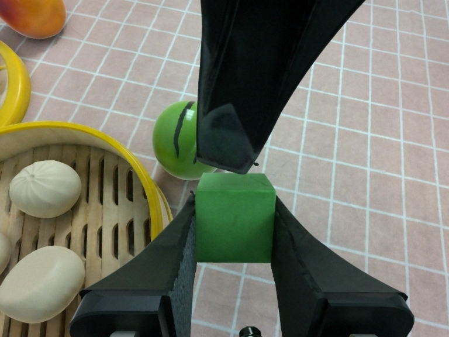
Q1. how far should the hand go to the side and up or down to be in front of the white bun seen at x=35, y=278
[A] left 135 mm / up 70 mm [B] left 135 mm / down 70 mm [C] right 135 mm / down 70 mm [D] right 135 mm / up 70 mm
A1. B

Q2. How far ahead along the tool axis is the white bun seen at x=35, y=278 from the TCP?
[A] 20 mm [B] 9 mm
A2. B

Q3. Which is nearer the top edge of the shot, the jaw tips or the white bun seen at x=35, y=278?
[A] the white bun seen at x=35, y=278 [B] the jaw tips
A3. B

